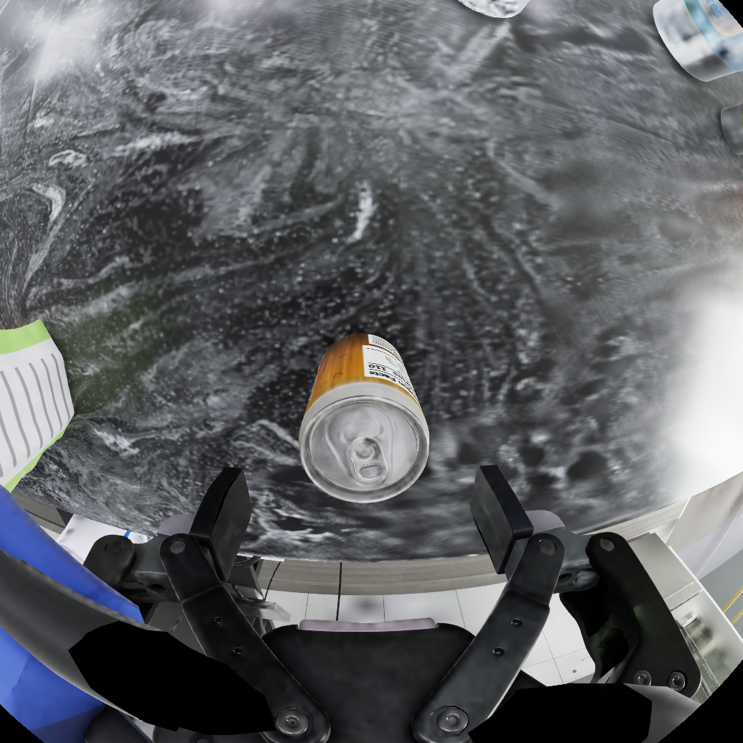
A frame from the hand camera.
The breadth of the small brown can at (377,417) is about 0.054 metres.
The small brown can at (377,417) appears at a camera distance of 0.139 metres.
